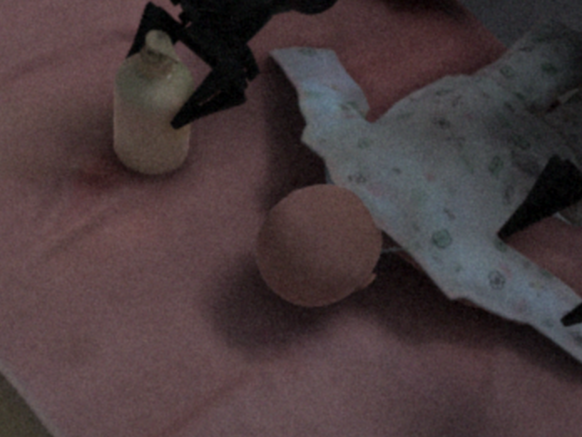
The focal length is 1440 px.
> How far does the cream pump bottle located at (139, 123) lie from the point of view of this shot? (Unit: cm)
From the lens, the cream pump bottle located at (139, 123) is about 137 centimetres away.
> Find out if the baby doll located at (477, 129) is farther than 71 centimetres from the camera
Reply YES or NO.
YES
> Depth of pixel (517, 285) from the viewer? (Unit: cm)
The camera sees pixel (517, 285) at a depth of 137 centimetres.
> Tell me the distance between the camera and pixel (515, 268). (Unit: cm)
In camera coordinates, pixel (515, 268) has a depth of 138 centimetres.
> distance camera pixel (557, 47)
(Unit: cm)
From the lens, pixel (557, 47) is about 155 centimetres away.
> So how far away from us is pixel (258, 210) in this picture? (Unit: cm)
Pixel (258, 210) appears at a camera distance of 144 centimetres.
> What's the length of the vector from the cream pump bottle located at (139, 123) to the baby doll located at (477, 129)? (Unit: cm)
Straight-line distance, the cream pump bottle located at (139, 123) to the baby doll located at (477, 129): 33 centimetres.
> how far is it pixel (153, 74) to pixel (517, 285)
(Unit: cm)
Pixel (517, 285) lies at a distance from pixel (153, 74) of about 39 centimetres.
